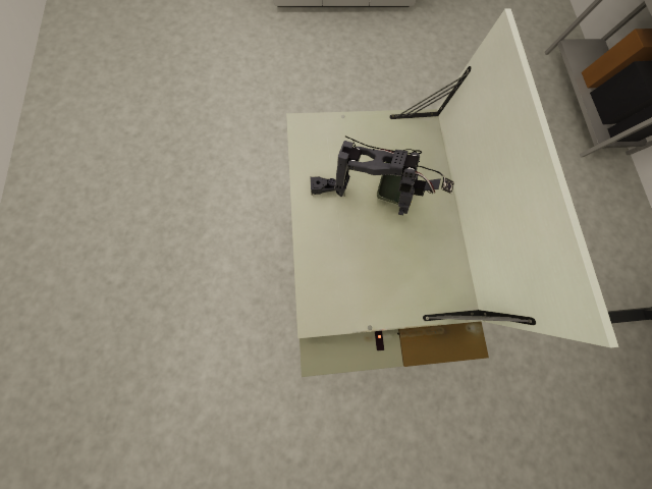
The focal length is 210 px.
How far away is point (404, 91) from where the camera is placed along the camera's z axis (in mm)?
1725

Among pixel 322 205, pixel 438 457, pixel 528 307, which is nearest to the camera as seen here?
pixel 528 307

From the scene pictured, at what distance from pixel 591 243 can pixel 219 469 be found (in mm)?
2813

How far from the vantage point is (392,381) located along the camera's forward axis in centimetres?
130.0

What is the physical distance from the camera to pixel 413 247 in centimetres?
70.4

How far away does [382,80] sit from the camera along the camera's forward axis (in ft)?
5.690

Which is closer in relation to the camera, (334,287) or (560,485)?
(334,287)

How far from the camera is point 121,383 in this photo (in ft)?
4.038

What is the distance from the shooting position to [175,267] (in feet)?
4.500

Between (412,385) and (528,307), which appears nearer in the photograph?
(528,307)

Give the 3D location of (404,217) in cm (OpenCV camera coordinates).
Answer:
(26.7, -9.1, 72.3)

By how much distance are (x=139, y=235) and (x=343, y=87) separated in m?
1.846

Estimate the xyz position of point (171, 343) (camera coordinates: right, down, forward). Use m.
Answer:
(-0.928, 0.597, 1.283)

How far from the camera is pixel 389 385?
129.5 centimetres

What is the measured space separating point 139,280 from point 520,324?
6.078ft

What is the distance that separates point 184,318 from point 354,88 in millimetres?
2064

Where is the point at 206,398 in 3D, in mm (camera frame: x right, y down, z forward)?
(-693, 893, 1236)

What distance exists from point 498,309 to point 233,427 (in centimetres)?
146.1

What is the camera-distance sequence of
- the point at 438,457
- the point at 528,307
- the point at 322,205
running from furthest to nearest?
the point at 438,457 → the point at 322,205 → the point at 528,307

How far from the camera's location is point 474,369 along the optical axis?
1336mm

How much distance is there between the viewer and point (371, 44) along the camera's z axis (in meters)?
1.803

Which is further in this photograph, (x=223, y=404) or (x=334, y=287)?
(x=223, y=404)

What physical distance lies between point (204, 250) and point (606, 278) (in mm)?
2772
